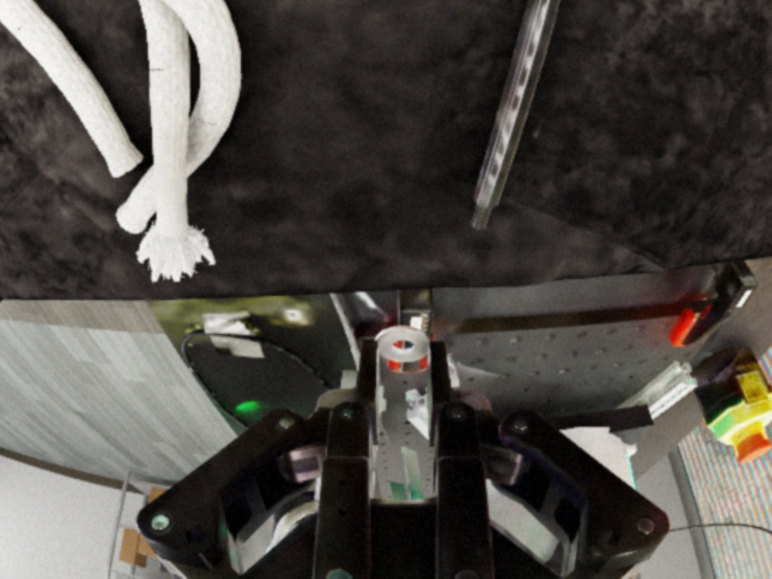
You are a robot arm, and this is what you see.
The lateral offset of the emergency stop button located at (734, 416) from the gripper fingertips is 12.5 in right.
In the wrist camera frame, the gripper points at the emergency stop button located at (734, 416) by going down.
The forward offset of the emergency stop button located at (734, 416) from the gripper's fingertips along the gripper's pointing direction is 4.0 in.
